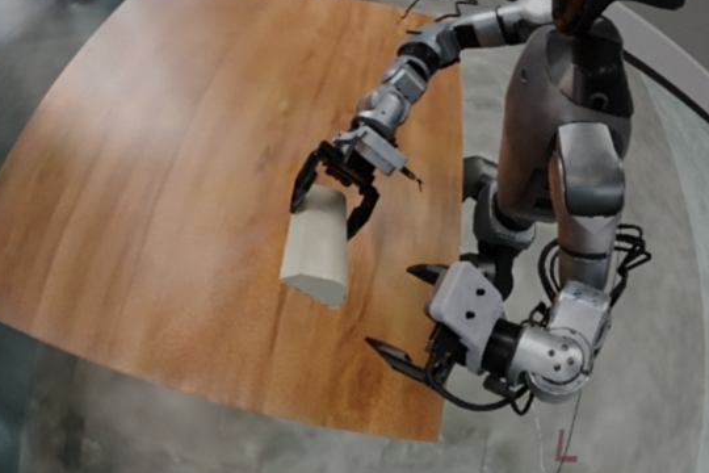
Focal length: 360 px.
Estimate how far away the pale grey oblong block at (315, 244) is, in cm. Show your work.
Physical size ≈ 6.3 cm
Edges: (286, 239), (346, 251)
Apparent size = √((346 - 286)² + (251 - 239)²) = 61 px
Distance = focal length × physical size / apparent size = 360 × 6.3 / 61 = 37.2 cm
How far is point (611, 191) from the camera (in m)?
0.272
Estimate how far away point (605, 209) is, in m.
0.287
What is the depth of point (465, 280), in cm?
25.1
